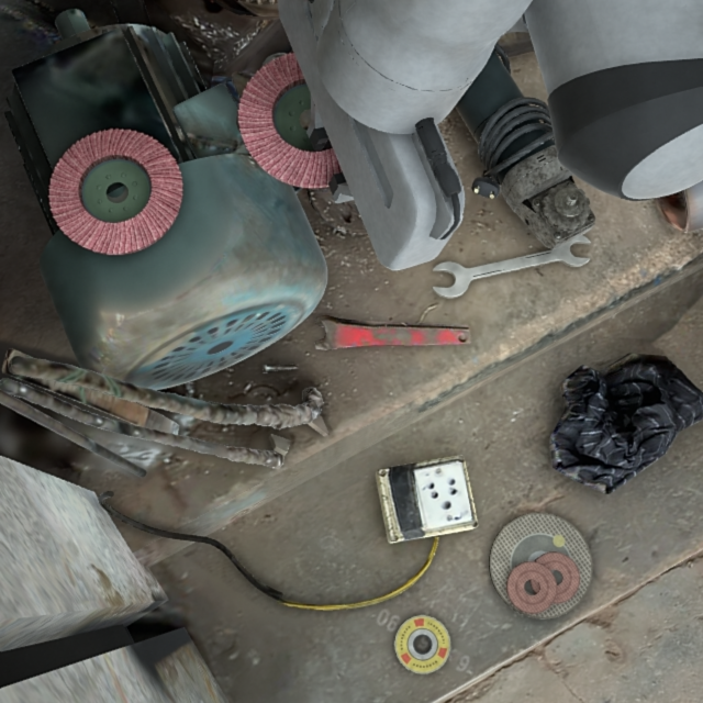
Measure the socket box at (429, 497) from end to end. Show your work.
Real size: about 9.0 cm
Edges: (381, 506), (470, 491)
Size in the image = sqrt((470 - 381)^2 + (506 - 491)^2) = 90 px
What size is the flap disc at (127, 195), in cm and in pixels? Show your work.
Real size: about 10.3 cm
Edges: (55, 167), (176, 215)
Size in the image = sqrt((176 - 55)^2 + (215 - 167)^2) = 130 px
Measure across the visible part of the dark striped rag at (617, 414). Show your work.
Real size: about 16.1 cm
Edges: (557, 471), (672, 363)
Size in the image = sqrt((672 - 557)^2 + (471 - 363)^2) = 158 px
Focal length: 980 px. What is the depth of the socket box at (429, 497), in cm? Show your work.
Distance from the camera = focal length * real size / size in the image = 980 * 9.0 / 90 = 98.0 cm
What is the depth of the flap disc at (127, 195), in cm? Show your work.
Distance from the camera = focal length * real size / size in the image = 980 * 10.3 / 130 = 77.6 cm
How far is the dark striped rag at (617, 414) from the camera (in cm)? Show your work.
Distance from the camera = focal length * real size / size in the image = 980 * 16.1 / 158 = 99.9 cm
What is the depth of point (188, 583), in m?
0.971
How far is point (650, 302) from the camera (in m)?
1.048
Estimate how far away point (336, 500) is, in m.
0.994
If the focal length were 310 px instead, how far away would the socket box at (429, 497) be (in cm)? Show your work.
Distance from the camera = focal length * real size / size in the image = 310 * 9.0 / 90 = 31.0 cm
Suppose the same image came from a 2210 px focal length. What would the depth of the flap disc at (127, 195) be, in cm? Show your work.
Distance from the camera = focal length * real size / size in the image = 2210 * 10.3 / 130 = 175.1 cm
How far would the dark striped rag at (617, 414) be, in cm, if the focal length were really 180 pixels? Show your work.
Distance from the camera = focal length * real size / size in the image = 180 * 16.1 / 158 = 18.3 cm
